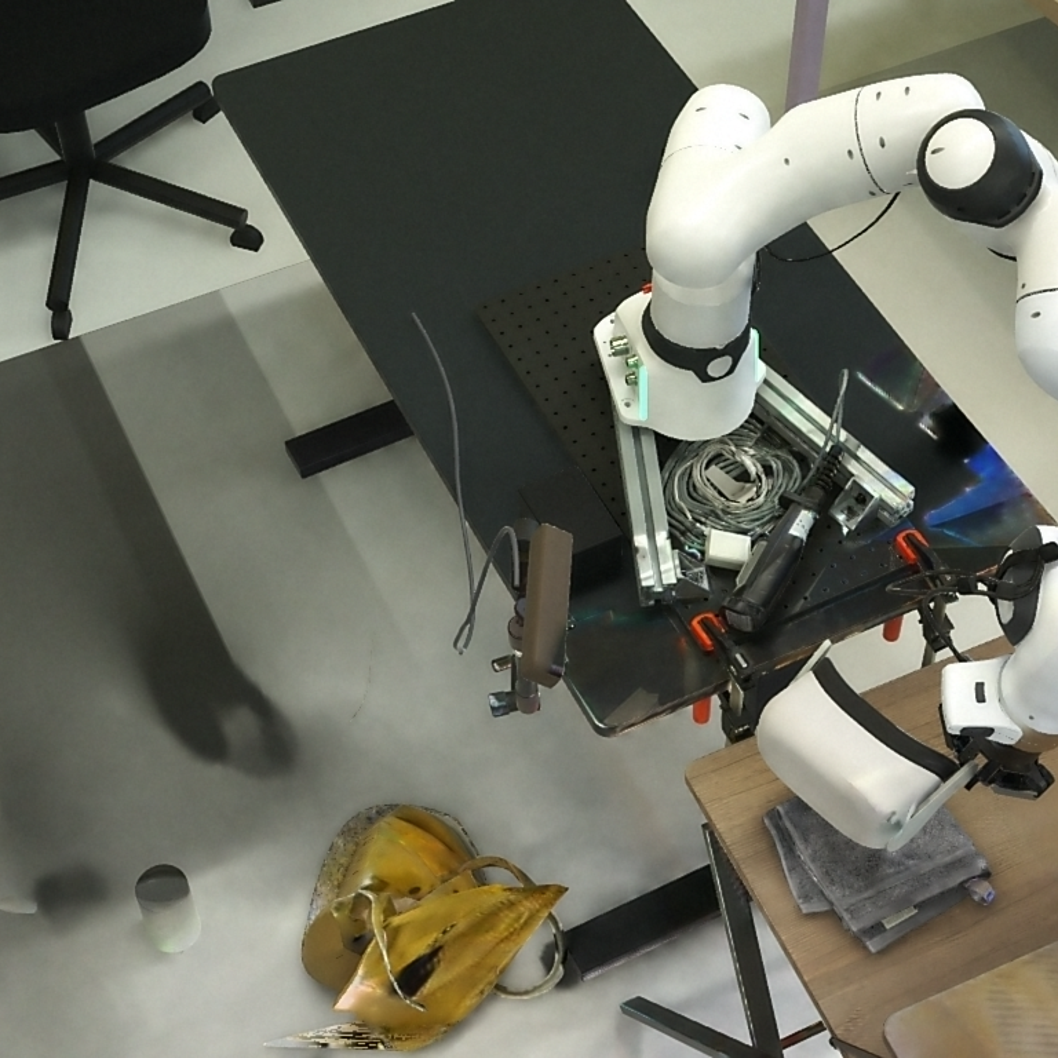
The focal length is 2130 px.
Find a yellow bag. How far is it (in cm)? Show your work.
Location: (430, 909)
Edge pixels: (308, 914), (546, 991)
Size in pixels = sqrt((546 - 308)^2 + (991 - 914)^2) = 250 px
Actual size: about 33.9 cm
Distance from the camera = focal length * actual size / size in pixels = 2130 * 33.9 / 250 = 288.8 cm
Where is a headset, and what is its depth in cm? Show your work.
Location: (795, 732)
Edge pixels: (781, 691), (931, 815)
Size in pixels = sqrt((931 - 781)^2 + (815 - 691)^2) = 195 px
Actual size: about 19.2 cm
Distance from the camera = focal length * actual size / size in pixels = 2130 * 19.2 / 195 = 209.7 cm
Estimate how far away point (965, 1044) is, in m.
1.978
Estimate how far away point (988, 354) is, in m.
3.652
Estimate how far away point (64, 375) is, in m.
3.612
